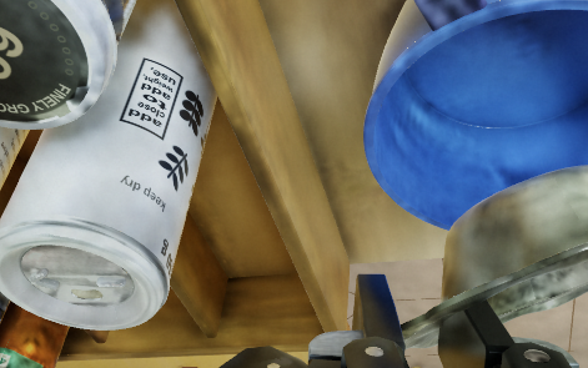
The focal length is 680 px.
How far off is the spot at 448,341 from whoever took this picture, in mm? ~161 mm
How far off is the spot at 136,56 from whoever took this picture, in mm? ~213 mm
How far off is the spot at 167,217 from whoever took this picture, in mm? ~191 mm
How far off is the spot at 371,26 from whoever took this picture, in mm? ~256 mm
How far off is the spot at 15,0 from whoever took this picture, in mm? ~146 mm
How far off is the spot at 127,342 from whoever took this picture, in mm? ~368 mm
